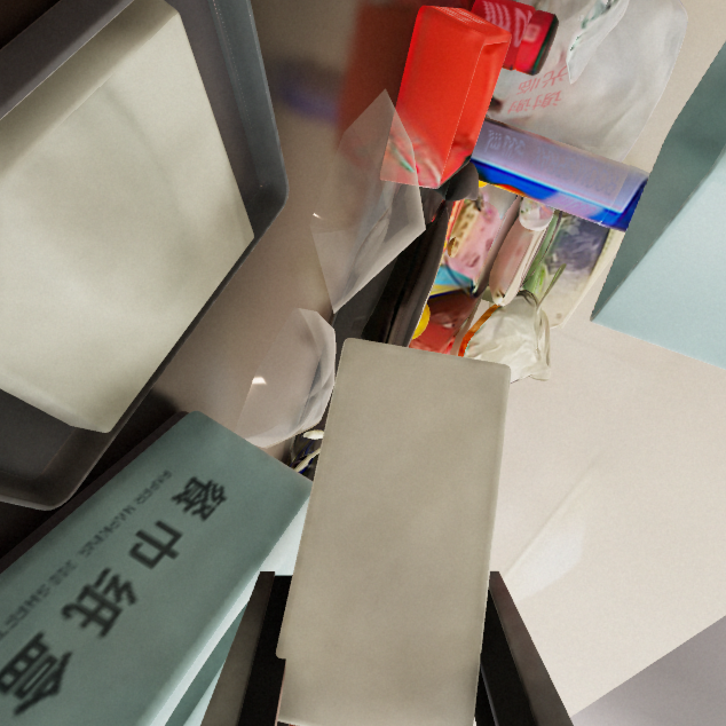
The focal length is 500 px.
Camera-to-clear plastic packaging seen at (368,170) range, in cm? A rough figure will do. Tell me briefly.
The depth is 29 cm.
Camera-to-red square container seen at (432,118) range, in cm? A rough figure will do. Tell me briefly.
The depth is 33 cm.
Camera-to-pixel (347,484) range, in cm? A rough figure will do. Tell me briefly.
The depth is 13 cm.
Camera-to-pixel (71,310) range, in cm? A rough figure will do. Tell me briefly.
The depth is 13 cm.
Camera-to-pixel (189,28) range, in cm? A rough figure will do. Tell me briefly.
The depth is 15 cm.
